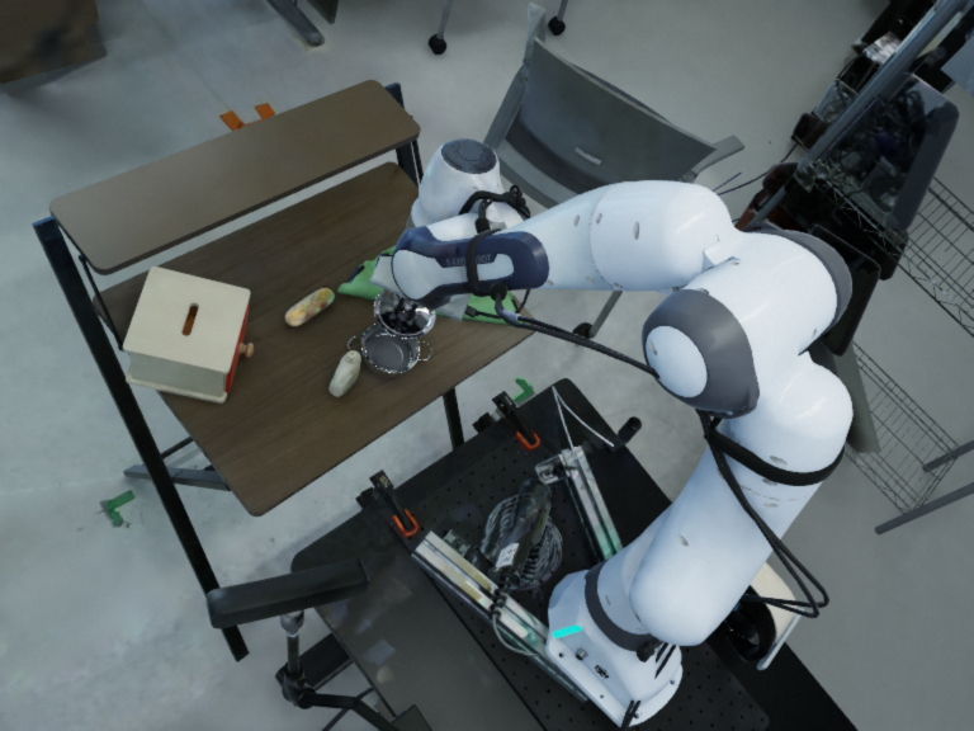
[request] Estimate the distance from the camera to the silver pot located at (x=374, y=349). I need it in m.
[reply] 1.46 m or so.
[request] Estimate depth: the cream detergent bottle. I need it in m.
[reply] Roughly 1.37 m from the viewpoint.
[request] How wide is the wooden box located at (x=189, y=369)? I need it in m.
[reply] roughly 0.18 m
[request] Checking: how far is the toy loaf from my camera right now? I need it in m.
[reply] The camera is 1.43 m from the toy loaf.
